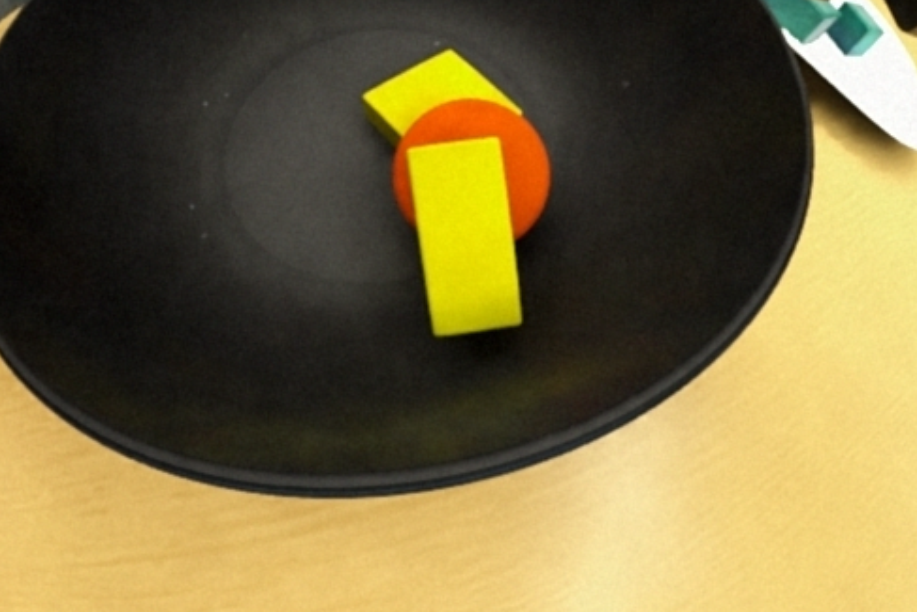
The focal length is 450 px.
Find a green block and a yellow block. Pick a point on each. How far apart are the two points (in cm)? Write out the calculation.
Green block: pixel (852, 27), depth ~ 14.7 cm
Yellow block: pixel (454, 245), depth ~ 7.2 cm
Difference in the image plane ~ 28.4 cm
Depth difference = 14.7 - 7.2 = 7.5 cm
Total distance = sqrt(difference in the image plane**2 + depth difference**2) = sqrt(28.4**2 + 7.5**2) = 29.4 cm
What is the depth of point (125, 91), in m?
0.095
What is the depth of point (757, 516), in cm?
9.8
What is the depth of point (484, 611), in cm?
9.0
